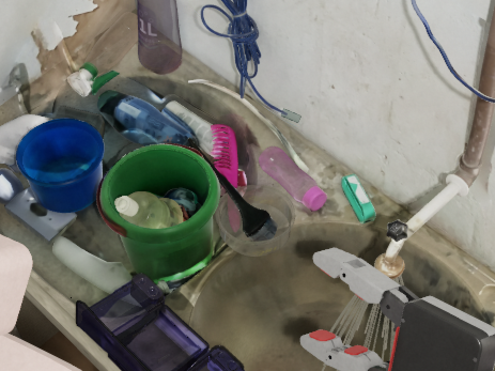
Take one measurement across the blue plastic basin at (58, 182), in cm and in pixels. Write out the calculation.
Real span ≈ 17.9 cm
Edges: (60, 118), (60, 212)
Span in pixels = 212 - 118 = 94 px
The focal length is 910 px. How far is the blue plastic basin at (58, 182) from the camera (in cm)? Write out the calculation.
Depth = focal length × real span / span in pixels = 910 × 17.9 / 94 = 173.3 cm
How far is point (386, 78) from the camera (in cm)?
145.5
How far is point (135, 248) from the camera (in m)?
1.569
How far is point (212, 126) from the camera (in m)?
1.789
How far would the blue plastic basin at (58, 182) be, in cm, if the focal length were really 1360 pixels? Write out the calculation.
Depth = focal length × real span / span in pixels = 1360 × 17.9 / 94 = 259.0 cm
